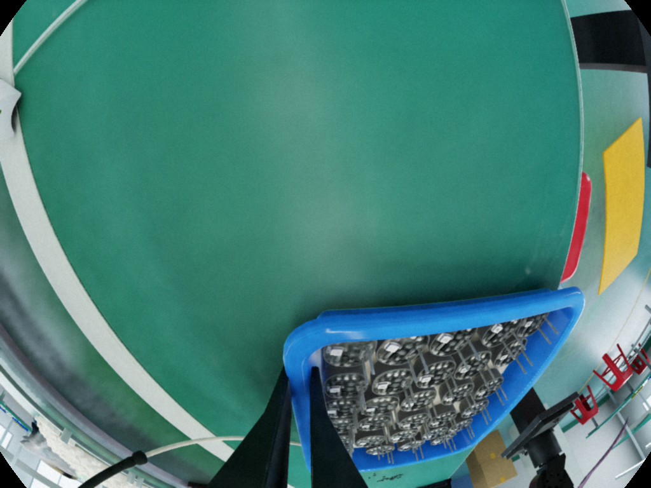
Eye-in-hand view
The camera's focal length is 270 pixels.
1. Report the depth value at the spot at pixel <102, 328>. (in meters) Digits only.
0.129
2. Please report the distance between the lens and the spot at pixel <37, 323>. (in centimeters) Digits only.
15.2
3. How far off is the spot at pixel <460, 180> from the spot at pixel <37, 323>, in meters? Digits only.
0.379
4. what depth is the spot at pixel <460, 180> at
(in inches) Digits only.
3.8
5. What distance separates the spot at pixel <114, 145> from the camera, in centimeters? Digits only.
8.2
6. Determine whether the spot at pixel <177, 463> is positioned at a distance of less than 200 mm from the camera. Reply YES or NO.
NO
